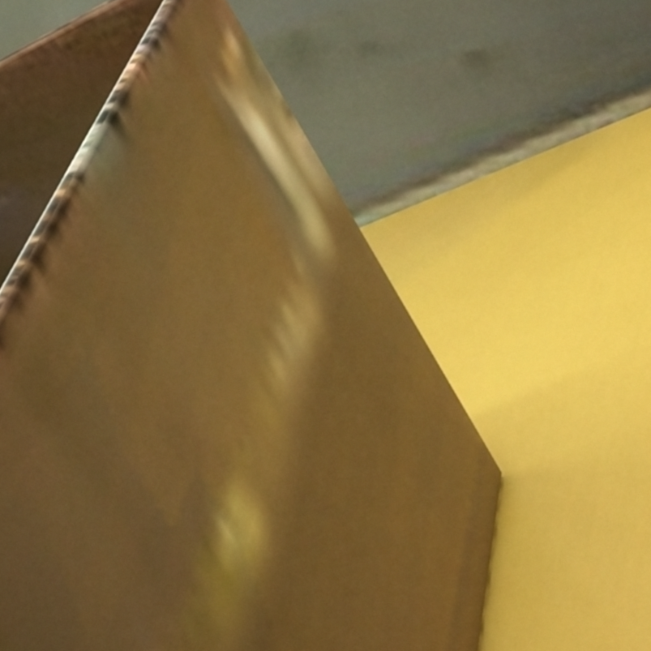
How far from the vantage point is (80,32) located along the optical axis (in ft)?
3.33

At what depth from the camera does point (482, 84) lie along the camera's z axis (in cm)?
143.2

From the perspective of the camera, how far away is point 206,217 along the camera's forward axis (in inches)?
34.54

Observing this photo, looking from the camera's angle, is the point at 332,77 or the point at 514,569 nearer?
the point at 514,569

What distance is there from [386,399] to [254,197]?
105 mm

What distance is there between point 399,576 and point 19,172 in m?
0.27

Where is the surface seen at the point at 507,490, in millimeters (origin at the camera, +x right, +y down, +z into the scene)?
(81, 73, 1074)

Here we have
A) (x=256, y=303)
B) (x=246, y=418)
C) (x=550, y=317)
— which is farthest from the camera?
(x=550, y=317)

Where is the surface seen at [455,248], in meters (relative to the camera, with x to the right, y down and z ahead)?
(0.074, -0.044, 1.377)

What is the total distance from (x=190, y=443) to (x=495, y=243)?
59.5 cm

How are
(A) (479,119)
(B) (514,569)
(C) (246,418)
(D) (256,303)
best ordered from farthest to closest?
(A) (479,119)
(B) (514,569)
(D) (256,303)
(C) (246,418)

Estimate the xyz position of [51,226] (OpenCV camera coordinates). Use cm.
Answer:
(-8.5, -3.1, 74.9)

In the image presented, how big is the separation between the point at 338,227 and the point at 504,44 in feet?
1.41

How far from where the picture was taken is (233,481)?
0.80m

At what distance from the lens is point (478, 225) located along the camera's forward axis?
4.561 feet

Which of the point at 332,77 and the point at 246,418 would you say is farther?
the point at 332,77

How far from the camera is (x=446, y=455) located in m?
1.02

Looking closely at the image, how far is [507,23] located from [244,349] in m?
0.60

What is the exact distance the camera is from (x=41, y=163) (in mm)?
1045

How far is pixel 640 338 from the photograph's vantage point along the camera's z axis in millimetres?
1142

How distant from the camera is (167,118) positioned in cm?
88.3

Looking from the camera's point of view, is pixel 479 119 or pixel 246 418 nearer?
pixel 246 418

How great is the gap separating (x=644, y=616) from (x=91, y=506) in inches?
11.85
